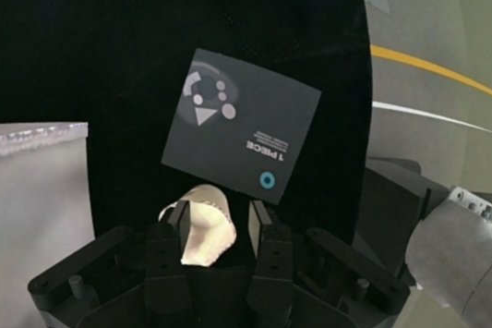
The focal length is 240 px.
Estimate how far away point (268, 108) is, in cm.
18.1
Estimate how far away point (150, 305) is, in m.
0.053
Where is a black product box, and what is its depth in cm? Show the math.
Position in the image: (229, 134)
Edge pixels: (178, 104), (301, 147)
Size in the image = sqrt((301 - 178)^2 + (147 - 104)^2) = 130 px
Physical size ≈ 10.5 cm
Distance = focal length * physical size / size in the image = 240 * 10.5 / 130 = 19.4 cm
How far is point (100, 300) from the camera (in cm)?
8.4
